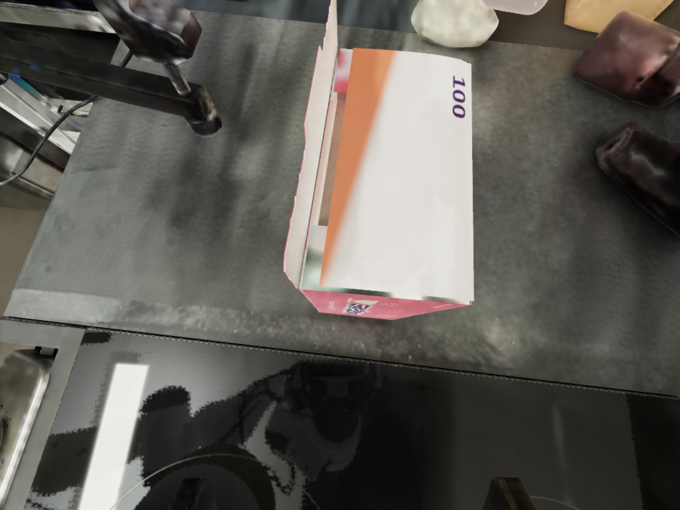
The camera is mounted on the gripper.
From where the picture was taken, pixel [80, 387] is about 225 mm away.
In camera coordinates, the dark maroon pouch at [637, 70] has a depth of 281 mm.
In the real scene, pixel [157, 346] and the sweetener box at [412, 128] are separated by 256 mm, point to point.
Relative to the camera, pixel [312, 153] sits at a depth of 103 mm.
